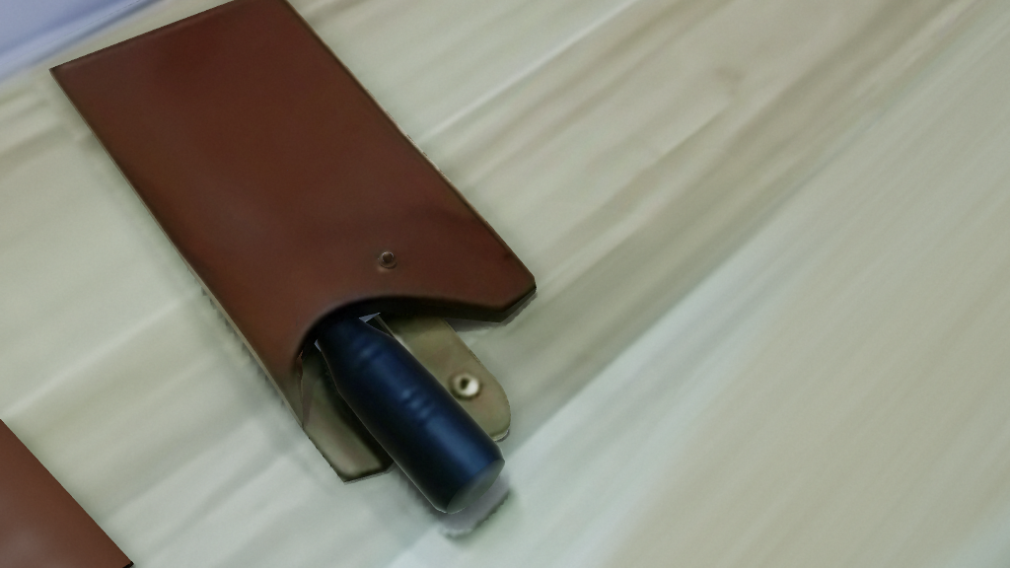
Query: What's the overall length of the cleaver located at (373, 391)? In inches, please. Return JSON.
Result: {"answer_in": 3.4}
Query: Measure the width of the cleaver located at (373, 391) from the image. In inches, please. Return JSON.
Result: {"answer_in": 1.2}
